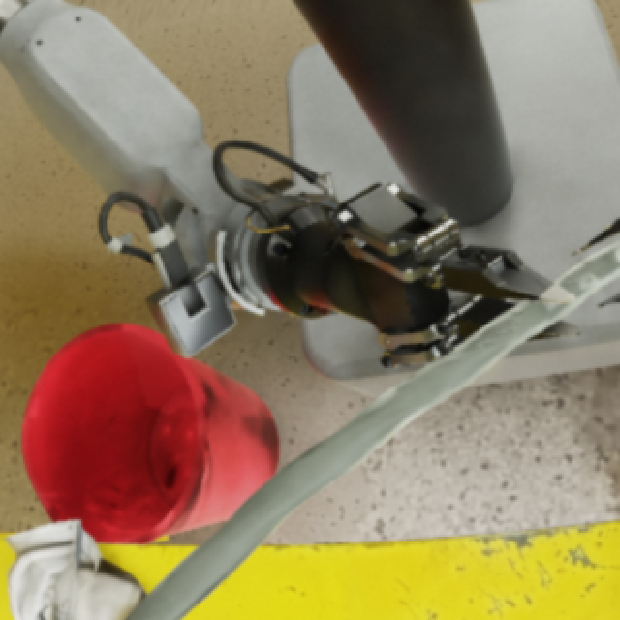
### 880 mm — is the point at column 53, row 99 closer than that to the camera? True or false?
true

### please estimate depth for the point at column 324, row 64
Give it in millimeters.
946 mm

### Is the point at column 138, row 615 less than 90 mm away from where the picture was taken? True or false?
false

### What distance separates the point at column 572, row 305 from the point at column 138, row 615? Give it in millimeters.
193 mm

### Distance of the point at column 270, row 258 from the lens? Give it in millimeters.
377 mm

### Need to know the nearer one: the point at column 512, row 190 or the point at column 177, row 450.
the point at column 512, row 190

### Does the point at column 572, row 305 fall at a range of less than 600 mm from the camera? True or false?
true

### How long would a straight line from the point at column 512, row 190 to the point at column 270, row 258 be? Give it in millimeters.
510 mm

